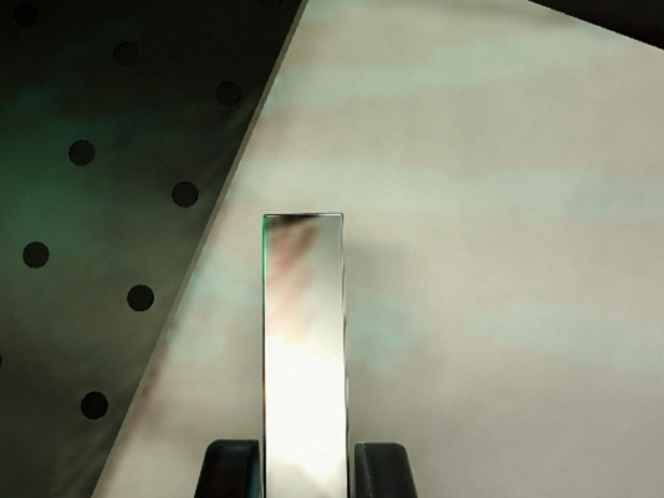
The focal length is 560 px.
**I want to know how far the short bar @ column 317, row 351 is from the camera.**
0.083 meters.

**What distance separates point column 73, row 395 from the camera?**
0.121 meters.

**How far into the scene is point column 592, row 263, counting from the camera?**
0.132 meters.

**How far off is point column 383, row 131 from whoever took this picture?**
0.134 meters.

